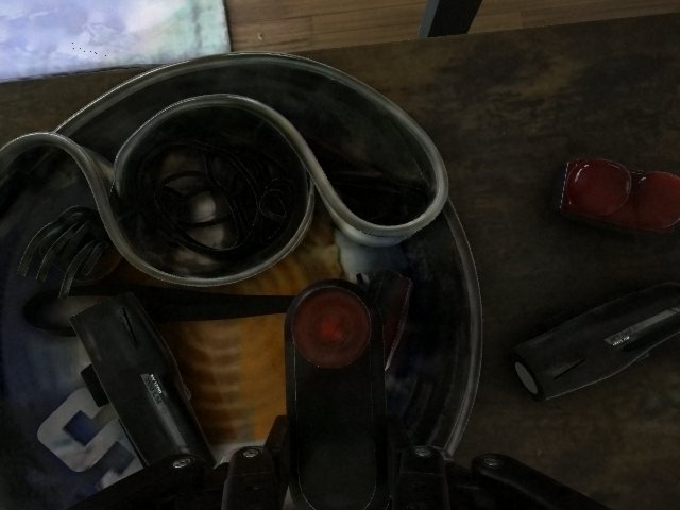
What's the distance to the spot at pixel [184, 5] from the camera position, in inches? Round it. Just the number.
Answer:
42
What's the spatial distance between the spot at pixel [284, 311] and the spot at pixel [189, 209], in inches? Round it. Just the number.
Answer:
3
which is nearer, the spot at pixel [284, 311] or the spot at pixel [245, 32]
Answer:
spot at pixel [284, 311]
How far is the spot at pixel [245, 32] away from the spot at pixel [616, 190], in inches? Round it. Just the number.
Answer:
44
